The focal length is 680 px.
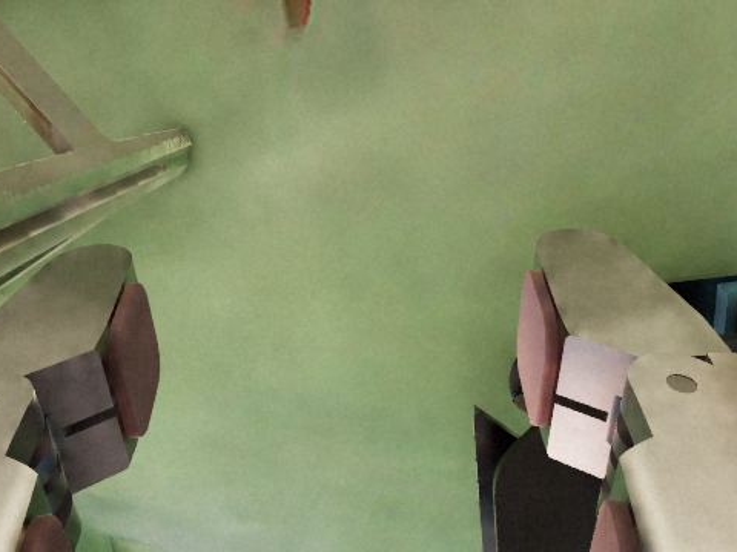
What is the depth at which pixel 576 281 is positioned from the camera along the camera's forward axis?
0.488 feet

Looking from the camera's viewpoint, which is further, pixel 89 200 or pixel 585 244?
pixel 89 200

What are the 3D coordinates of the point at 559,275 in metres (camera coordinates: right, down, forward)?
(0.042, 0.000, 0.151)

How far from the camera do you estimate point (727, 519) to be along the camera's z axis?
93 millimetres

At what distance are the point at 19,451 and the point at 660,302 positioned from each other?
0.124 meters

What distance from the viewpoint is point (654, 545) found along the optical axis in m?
0.090

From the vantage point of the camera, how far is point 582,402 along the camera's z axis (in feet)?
0.450

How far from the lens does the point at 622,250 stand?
0.160m

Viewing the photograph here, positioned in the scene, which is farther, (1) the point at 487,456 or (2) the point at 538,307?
(1) the point at 487,456

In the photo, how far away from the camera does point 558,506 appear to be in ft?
2.153

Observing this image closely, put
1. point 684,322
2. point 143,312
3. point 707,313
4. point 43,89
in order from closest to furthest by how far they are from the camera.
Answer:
1. point 684,322
2. point 143,312
3. point 43,89
4. point 707,313

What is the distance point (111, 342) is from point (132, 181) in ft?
1.761

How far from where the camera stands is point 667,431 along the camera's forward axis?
0.107 meters

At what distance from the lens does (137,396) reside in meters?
0.148

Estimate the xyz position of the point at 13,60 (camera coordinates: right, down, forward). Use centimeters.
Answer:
(-28.2, -17.1, 52.6)

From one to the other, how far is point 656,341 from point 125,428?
0.361 ft

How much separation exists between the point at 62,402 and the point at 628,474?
4.06 inches

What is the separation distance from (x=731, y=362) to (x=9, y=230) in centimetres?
45.9

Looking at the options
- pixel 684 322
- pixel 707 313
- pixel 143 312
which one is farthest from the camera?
pixel 707 313

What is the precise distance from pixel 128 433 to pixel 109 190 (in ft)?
1.614

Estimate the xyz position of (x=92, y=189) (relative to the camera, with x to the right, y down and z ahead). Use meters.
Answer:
(-0.232, -0.073, 0.561)

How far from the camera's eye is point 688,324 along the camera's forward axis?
0.134 m

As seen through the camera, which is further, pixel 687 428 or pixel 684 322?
pixel 684 322
